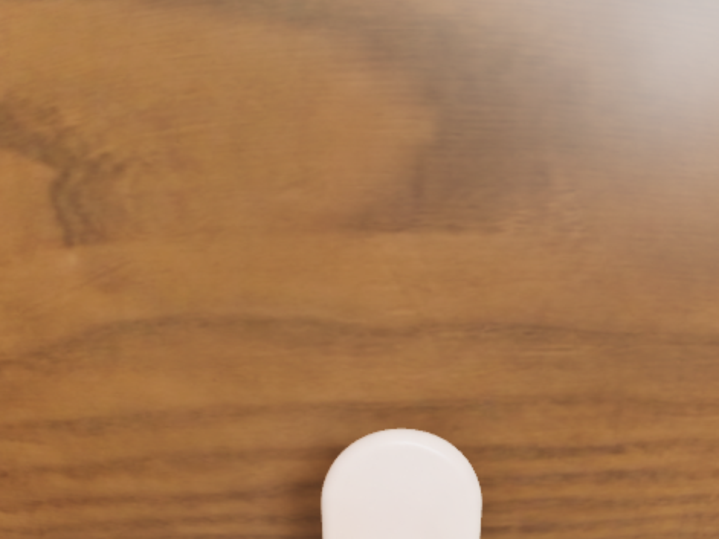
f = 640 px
The camera's distance to the spot at pixel column 718, row 423 comes out to four inches.
Along the camera's viewing axis, the spot at pixel column 570, row 503 is four inches out.
Along the camera's viewing axis, the spot at pixel column 324, row 437 is five inches out.
Looking through the camera, the spot at pixel column 451, row 138 is about four inches away.
